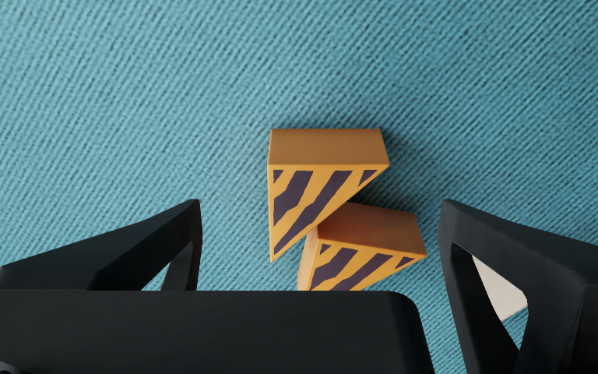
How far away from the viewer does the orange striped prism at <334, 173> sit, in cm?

It's roughly 19.0 centimeters from the lens.

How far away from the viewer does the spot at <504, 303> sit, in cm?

It's roughly 23.3 centimeters from the lens.

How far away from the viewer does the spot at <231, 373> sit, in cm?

It's roughly 7.8 centimeters from the lens.

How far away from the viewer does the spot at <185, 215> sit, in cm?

It's roughly 14.8 centimeters from the lens.

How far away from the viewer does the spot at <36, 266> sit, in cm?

It's roughly 9.6 centimeters from the lens.

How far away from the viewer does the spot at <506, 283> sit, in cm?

It's roughly 23.3 centimeters from the lens.

